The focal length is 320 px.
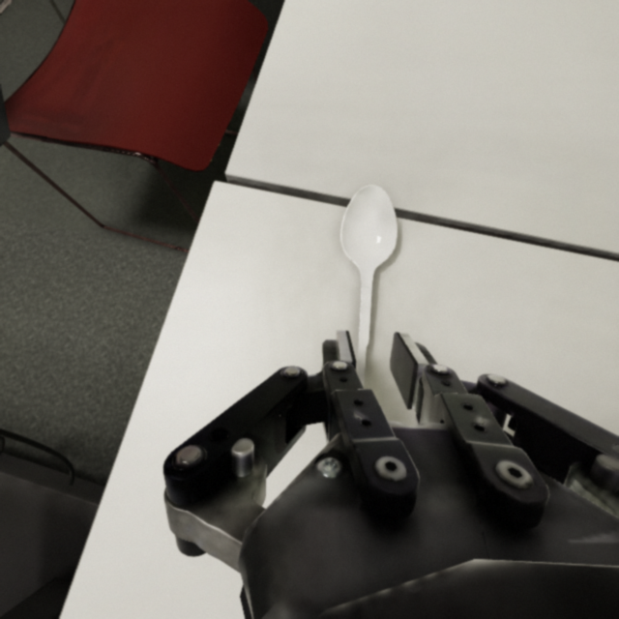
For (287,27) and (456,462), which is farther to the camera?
(287,27)

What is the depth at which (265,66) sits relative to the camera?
25.7 cm

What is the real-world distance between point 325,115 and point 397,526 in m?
0.265

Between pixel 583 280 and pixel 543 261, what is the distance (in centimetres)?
2.8

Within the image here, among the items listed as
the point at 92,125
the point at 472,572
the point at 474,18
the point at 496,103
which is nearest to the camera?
the point at 472,572

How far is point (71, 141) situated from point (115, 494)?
68.1 cm

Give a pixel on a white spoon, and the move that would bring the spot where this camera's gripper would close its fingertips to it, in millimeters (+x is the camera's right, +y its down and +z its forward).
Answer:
[372, 213], offset (12, -86, 48)

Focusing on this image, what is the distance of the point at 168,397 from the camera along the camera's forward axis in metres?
0.192

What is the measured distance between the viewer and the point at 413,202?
22.5 centimetres

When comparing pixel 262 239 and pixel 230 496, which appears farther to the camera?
pixel 262 239

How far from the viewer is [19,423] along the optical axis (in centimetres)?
88.0

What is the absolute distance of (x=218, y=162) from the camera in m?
1.104

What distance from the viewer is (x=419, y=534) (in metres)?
0.062

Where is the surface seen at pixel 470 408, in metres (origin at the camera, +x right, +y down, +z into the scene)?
(0.047, 0.029, 0.092)

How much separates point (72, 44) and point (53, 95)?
150 mm

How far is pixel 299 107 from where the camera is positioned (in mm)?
246

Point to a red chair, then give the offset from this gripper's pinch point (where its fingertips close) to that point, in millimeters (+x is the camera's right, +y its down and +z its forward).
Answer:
[152, 84], offset (-348, -474, 472)

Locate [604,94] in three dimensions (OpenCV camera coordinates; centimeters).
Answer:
(23.5, -17.1, 25.2)

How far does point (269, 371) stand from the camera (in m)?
0.196
